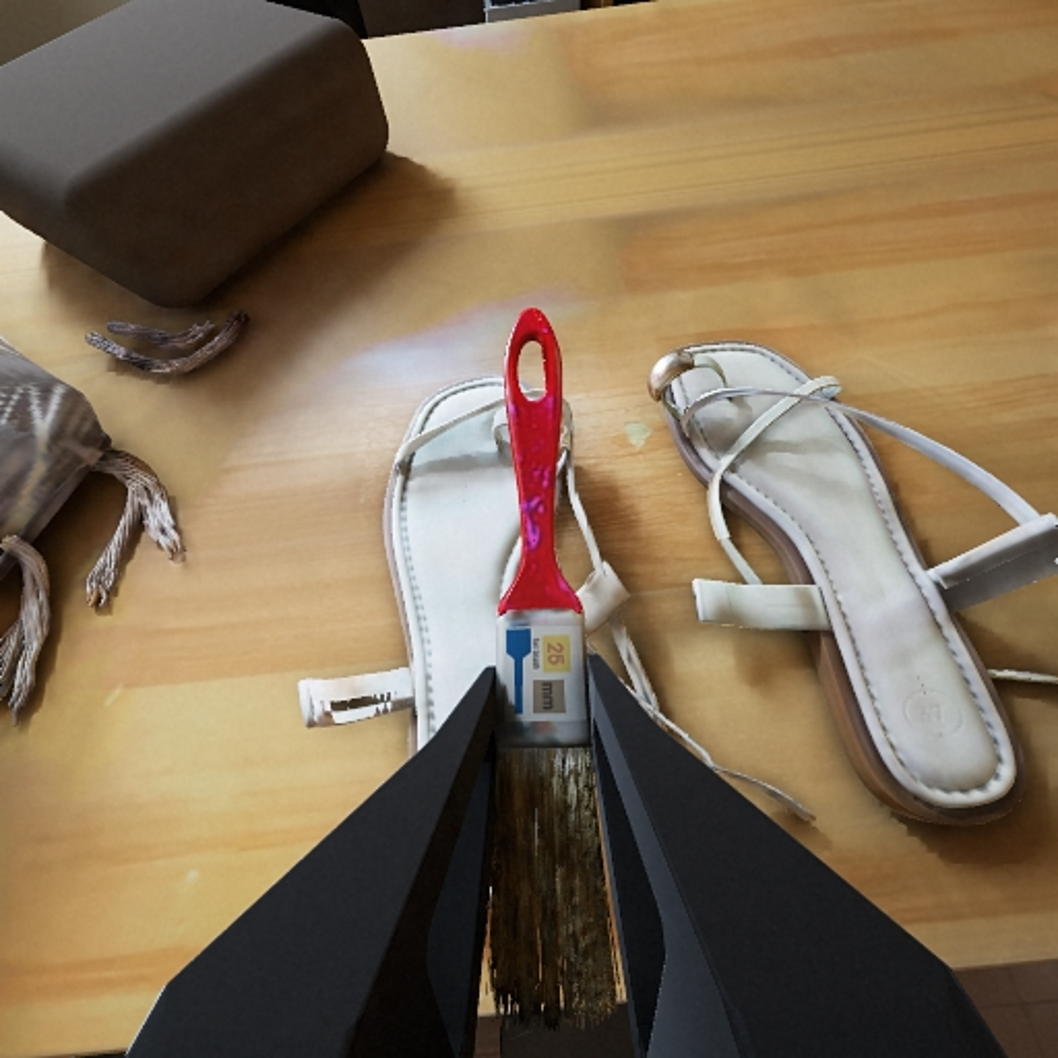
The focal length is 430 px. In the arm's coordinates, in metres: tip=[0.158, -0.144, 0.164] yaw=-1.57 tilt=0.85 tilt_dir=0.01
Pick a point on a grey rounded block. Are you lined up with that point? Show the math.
Grey rounded block: at (207, 118)
Where the gripper would land, going straight down: (549, 694)
Offset right in the image ~ -0.201 m
Offset up in the image ~ 0.336 m
Image right, in the arm's axes = (cos(yaw), sin(yaw)) = (cos(-1.57), sin(-1.57)) = (0.001, -1.000)
Image up, in the arm's axes = (-sin(yaw), cos(yaw)) = (1.000, 0.001)
Move = offset right * image right + offset up * image up = -0.201 * (0.001, -1.000) + 0.336 * (1.000, 0.001) = (0.336, 0.201) m
Target = tip + move = (0.158, -0.144) + (0.336, 0.201) = (0.494, 0.057) m
Length of the move = sqrt(0.336**2 + 0.201**2) = 0.392 m
Lined up (within 0.02 m)? 0.392 >= 0.02, so no
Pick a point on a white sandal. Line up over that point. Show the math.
White sandal: at (910, 699)
Where the gripper would land, going straight down: (549, 694)
Offset right in the image ~ 0.147 m
Offset up in the image ~ -0.006 m
Image right, in the arm's axes = (cos(yaw), sin(yaw)) = (cos(-1.57), sin(-1.57)) = (0.001, -1.000)
Image up, in the arm's axes = (-sin(yaw), cos(yaw)) = (1.000, 0.001)
Move = offset right * image right + offset up * image up = 0.147 * (0.001, -1.000) + (-0.006) * (1.000, 0.001) = (-0.006, -0.147) m
Target = tip + move = (0.158, -0.144) + (-0.006, -0.147) = (0.152, -0.291) m
Length of the move = sqrt((-0.006)**2 + (-0.147)**2) = 0.147 m
Lined up before moving (within 0.02 m)? 0.147 >= 0.02, so no
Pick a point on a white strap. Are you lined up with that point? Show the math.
White strap: at (751, 575)
Where the gripper would land, going straight down: (549, 694)
Offset right in the image ~ 0.101 m
Offset up in the image ~ 0.052 m
Image right, in the arm's axes = (cos(yaw), sin(yaw)) = (cos(-1.57), sin(-1.57)) = (0.001, -1.000)
Image up, in the arm's axes = (-sin(yaw), cos(yaw)) = (1.000, 0.001)
Move = offset right * image right + offset up * image up = 0.101 * (0.001, -1.000) + 0.052 * (1.000, 0.001) = (0.052, -0.101) m
Target = tip + move = (0.158, -0.144) + (0.052, -0.101) = (0.210, -0.245) m
Length of the move = sqrt(0.052**2 + (-0.101)**2) = 0.114 m
Lined up (within 0.02 m)? 0.114 >= 0.02, so no
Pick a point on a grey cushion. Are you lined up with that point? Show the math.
Grey cushion: at (36, 424)
Where the gripper would land, going straight down: (549, 694)
Offset right in the image ~ -0.275 m
Offset up in the image ~ 0.141 m
Image right, in the arm's axes = (cos(yaw), sin(yaw)) = (cos(-1.57), sin(-1.57)) = (0.001, -1.000)
Image up, in the arm's axes = (-sin(yaw), cos(yaw)) = (1.000, 0.001)
Move = offset right * image right + offset up * image up = -0.275 * (0.001, -1.000) + 0.141 * (1.000, 0.001) = (0.141, 0.275) m
Target = tip + move = (0.158, -0.144) + (0.141, 0.275) = (0.299, 0.131) m
Length of the move = sqrt(0.141**2 + 0.275**2) = 0.309 m
Lined up (within 0.02 m)? 0.309 >= 0.02, so no
